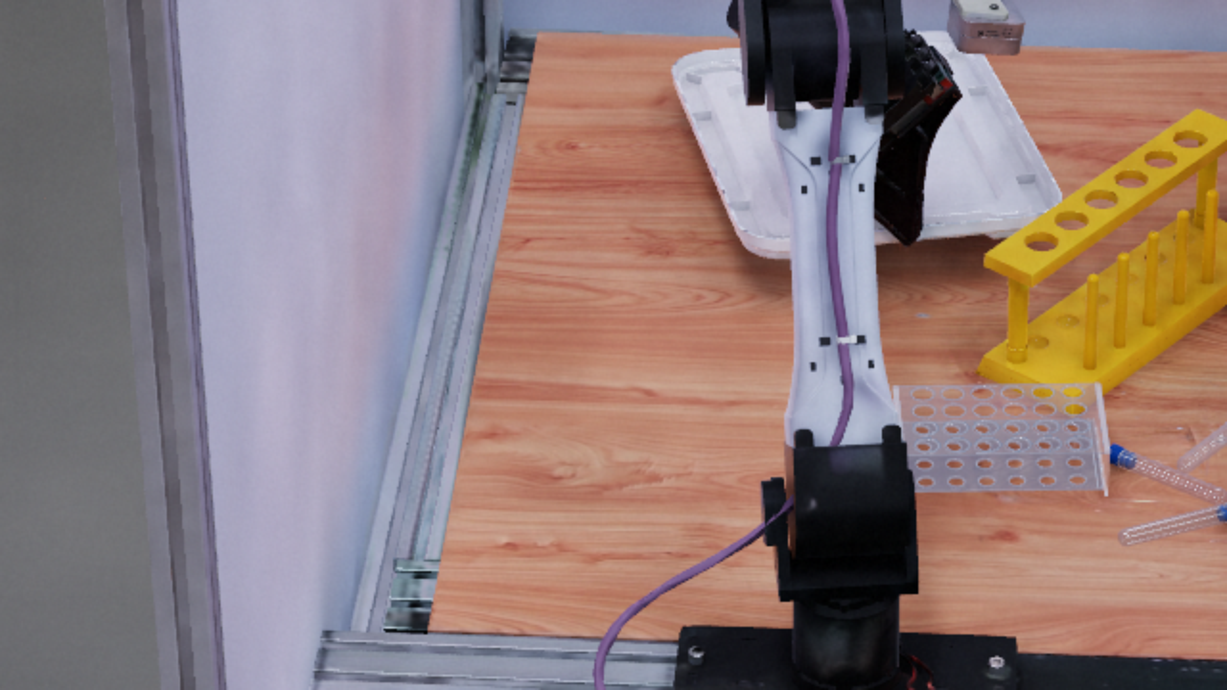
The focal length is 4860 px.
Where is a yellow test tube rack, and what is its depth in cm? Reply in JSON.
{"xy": [1191, 250], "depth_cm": 323.7}
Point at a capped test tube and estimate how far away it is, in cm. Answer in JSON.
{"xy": [1199, 520], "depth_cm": 299.4}
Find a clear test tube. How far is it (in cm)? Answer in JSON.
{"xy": [1130, 457], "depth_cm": 304.7}
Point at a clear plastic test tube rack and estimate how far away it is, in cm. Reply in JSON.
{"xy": [999, 455], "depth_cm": 306.0}
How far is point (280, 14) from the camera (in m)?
2.677
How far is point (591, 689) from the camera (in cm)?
289.4
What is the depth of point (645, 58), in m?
3.482
